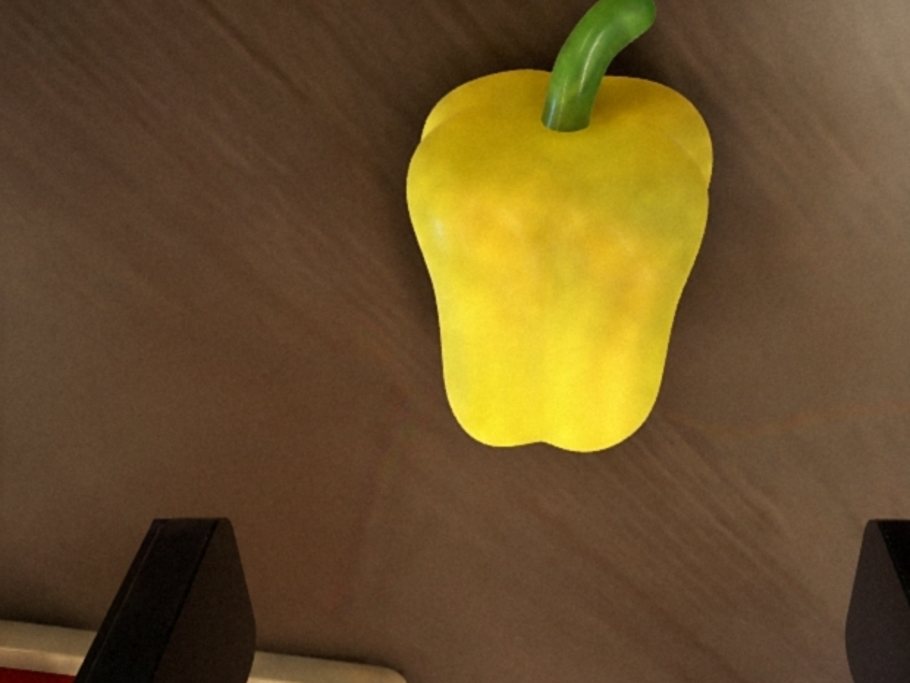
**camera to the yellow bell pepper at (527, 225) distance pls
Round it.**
5 inches.

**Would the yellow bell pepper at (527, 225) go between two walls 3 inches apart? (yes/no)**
Yes.

